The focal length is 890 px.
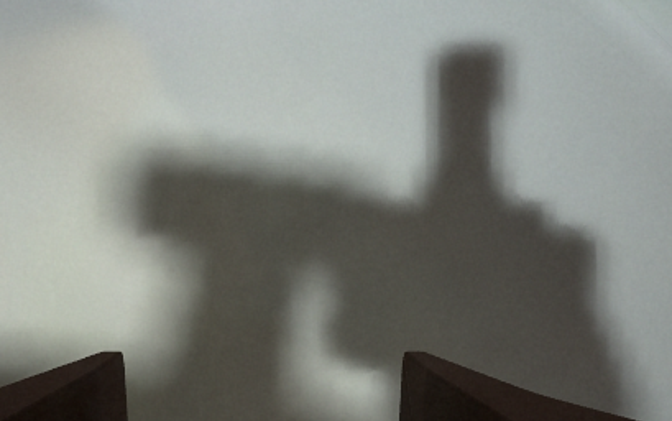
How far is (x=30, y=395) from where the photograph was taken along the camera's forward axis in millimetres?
78

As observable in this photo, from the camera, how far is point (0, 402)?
0.246 feet

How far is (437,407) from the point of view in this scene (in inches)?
3.64

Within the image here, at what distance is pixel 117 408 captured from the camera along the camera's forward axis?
0.108 meters

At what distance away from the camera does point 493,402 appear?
0.256ft

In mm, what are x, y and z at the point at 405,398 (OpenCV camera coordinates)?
(9, 24, 113)

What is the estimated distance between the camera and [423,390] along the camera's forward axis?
0.099 m

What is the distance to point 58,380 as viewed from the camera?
0.087 meters

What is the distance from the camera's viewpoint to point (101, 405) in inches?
3.83

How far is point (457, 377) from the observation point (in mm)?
92
